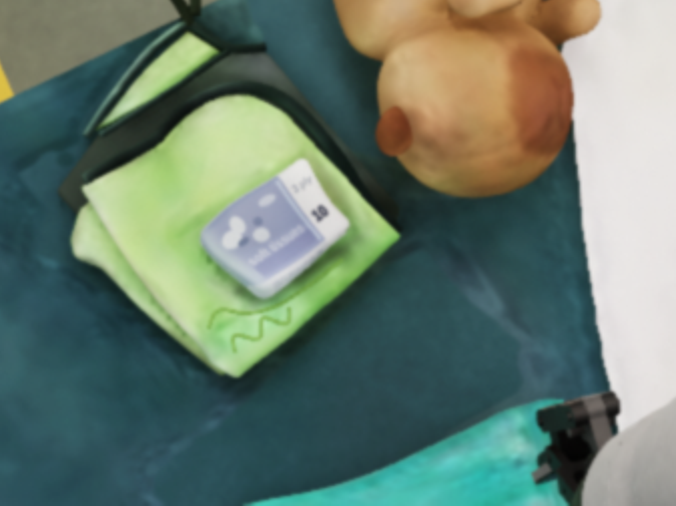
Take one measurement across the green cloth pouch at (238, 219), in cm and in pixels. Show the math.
True span ≈ 17.9 cm
Edge pixels: (110, 90), (324, 305)
Span in pixels = √((324 - 110)² + (305 - 90)²) = 303 px
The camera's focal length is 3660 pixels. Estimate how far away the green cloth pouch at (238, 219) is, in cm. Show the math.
Distance from the camera = focal length · true span / span in pixels = 3660 · 17.9 / 303 = 216.2 cm
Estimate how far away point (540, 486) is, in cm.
201.7
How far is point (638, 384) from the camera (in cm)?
206.2
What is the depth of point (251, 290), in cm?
206.5
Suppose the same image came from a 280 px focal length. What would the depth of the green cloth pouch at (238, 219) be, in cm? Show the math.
Distance from the camera = focal length · true span / span in pixels = 280 · 17.9 / 303 = 16.5 cm
